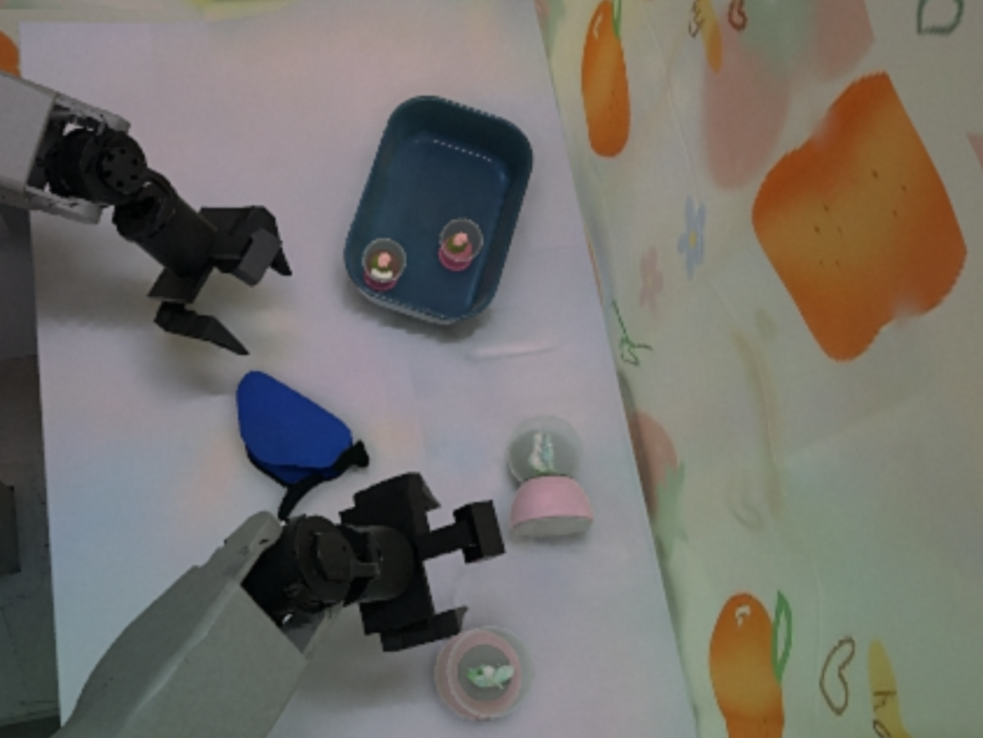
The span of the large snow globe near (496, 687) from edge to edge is 3.0 in.
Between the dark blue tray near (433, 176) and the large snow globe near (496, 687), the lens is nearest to the large snow globe.
